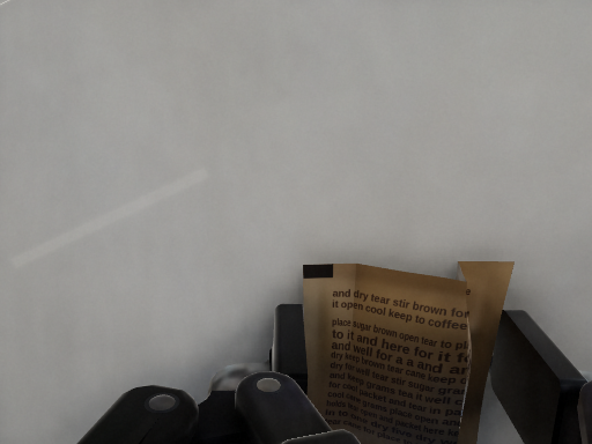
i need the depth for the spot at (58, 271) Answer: 15.9 cm
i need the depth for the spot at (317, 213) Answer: 15.8 cm
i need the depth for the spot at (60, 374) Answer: 16.7 cm
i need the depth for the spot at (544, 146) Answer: 15.5 cm
